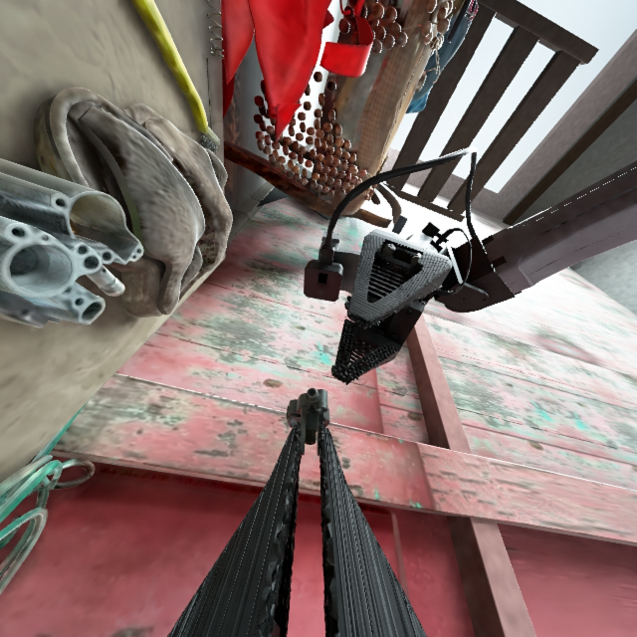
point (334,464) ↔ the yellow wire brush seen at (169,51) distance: 308 mm
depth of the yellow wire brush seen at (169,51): 160 mm
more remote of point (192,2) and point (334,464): point (192,2)
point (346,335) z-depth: 218 mm
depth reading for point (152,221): 148 mm
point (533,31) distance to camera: 603 mm
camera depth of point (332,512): 66 mm
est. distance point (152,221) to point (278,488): 186 mm
